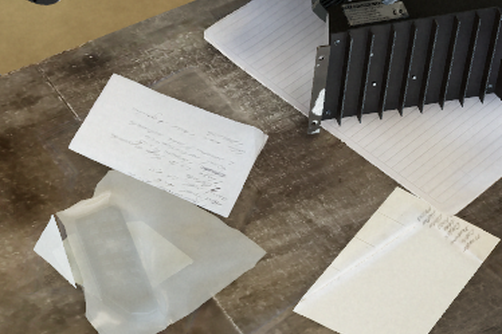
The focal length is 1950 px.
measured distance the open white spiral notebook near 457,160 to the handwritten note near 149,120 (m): 0.3
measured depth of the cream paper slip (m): 1.6
